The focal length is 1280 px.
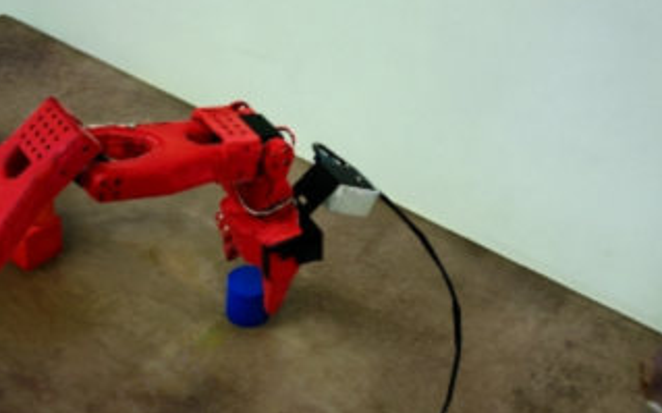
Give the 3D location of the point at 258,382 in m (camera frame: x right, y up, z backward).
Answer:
(-0.056, -0.135, -0.987)

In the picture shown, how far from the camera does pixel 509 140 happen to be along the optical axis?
3.607 ft

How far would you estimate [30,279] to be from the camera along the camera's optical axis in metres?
1.057

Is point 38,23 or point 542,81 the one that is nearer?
point 542,81

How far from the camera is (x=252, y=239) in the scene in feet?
3.086

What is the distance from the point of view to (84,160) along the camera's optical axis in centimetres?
80.3

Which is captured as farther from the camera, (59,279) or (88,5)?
(88,5)

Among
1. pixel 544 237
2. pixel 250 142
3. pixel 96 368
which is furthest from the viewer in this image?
pixel 544 237

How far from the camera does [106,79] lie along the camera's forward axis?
130.3 centimetres

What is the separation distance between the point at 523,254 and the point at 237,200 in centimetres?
31.9

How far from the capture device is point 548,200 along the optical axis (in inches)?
43.52

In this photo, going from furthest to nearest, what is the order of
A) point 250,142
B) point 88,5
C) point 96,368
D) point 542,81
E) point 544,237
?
point 88,5, point 544,237, point 542,81, point 96,368, point 250,142

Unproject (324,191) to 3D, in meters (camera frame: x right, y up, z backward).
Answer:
(-0.005, 0.011, -0.966)

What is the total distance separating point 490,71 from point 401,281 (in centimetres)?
19.5

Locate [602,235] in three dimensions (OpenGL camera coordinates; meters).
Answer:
(0.234, -0.025, -1.089)

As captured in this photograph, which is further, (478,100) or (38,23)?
(38,23)

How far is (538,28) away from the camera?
40.48 inches

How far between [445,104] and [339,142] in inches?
5.40

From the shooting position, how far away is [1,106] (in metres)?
1.248

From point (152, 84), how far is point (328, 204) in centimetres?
43.0

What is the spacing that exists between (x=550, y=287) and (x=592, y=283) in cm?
4.2

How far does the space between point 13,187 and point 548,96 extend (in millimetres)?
464

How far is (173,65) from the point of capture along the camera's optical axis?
51.37 inches
